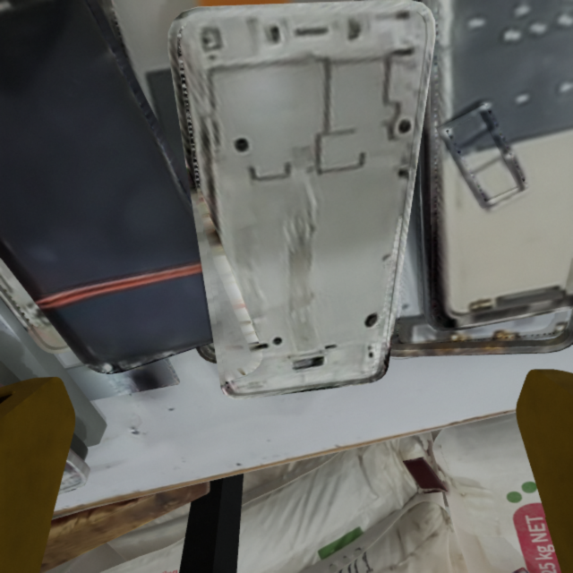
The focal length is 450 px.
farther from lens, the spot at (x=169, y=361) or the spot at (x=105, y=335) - The spot at (x=169, y=361)
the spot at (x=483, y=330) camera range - 8 inches
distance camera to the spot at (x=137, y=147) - 5 inches
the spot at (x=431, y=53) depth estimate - 5 inches
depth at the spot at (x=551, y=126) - 6 inches
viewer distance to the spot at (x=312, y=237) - 6 inches
